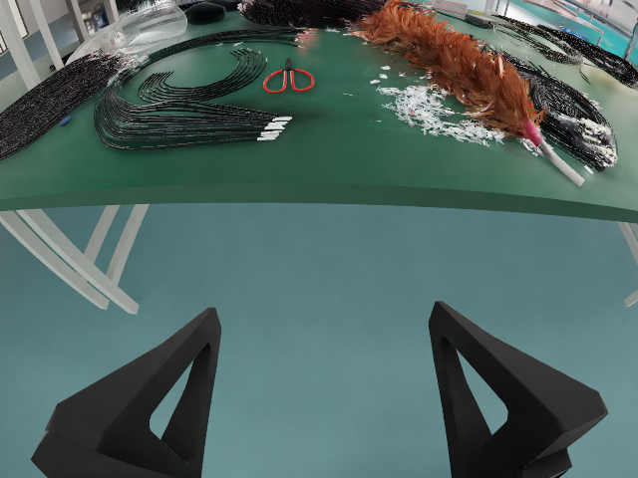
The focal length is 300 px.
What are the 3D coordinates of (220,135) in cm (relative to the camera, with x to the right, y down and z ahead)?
(-11.7, -12.3, 33.6)

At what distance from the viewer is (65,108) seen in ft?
1.453

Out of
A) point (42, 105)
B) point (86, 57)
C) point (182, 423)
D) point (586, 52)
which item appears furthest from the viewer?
point (586, 52)

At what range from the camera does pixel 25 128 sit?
1.370 feet

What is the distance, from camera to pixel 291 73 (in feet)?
1.422

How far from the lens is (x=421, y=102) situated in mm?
374

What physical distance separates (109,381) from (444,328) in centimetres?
11.1

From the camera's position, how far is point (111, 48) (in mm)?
523

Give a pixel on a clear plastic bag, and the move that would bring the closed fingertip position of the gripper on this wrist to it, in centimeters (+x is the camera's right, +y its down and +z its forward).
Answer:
(169, 19), offset (-45.4, -69.8, 55.7)

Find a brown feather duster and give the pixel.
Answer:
(503,88)

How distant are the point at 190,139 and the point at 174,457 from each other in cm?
34.7

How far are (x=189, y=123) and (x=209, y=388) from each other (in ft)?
1.084

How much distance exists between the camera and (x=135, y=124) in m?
0.344

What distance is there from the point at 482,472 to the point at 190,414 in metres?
0.101

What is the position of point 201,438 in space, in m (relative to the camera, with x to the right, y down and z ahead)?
(-0.044, 0.075, 0.091)

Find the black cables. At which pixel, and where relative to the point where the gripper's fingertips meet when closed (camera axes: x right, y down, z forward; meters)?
(571,54), offset (0.982, -0.752, 0.616)

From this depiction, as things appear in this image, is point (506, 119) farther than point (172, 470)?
Yes

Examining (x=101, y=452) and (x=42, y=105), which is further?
(x=42, y=105)

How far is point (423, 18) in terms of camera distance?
1.473 ft

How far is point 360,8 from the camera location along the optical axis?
0.559 meters
